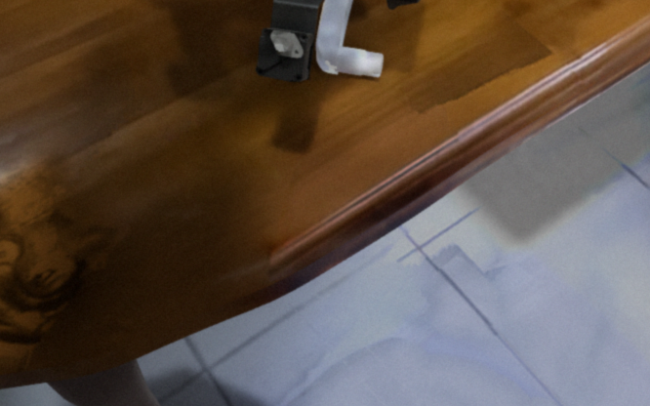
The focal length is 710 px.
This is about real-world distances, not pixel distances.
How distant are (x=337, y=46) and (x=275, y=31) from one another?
11.8 cm

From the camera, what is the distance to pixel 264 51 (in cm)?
37.2

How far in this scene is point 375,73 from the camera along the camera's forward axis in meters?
0.48

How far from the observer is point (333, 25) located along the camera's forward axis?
0.49 m

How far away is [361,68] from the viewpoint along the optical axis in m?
0.48

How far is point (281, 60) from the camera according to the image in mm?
371

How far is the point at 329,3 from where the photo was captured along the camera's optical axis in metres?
0.50

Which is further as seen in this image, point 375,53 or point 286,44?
point 375,53

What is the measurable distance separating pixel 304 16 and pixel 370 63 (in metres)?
0.10

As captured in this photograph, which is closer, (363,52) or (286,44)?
(286,44)

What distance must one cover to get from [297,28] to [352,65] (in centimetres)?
9.6

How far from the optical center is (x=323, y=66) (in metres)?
0.48

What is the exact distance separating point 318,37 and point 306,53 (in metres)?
0.12

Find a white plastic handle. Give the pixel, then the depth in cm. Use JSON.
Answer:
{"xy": [354, 61], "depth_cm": 47.5}

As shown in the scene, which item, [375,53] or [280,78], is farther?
[375,53]

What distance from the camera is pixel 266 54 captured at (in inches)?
14.64

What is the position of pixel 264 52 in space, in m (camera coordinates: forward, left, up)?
(0.372, 0.032, 0.079)

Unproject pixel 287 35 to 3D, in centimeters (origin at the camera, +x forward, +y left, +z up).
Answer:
(36.5, 1.9, 8.6)
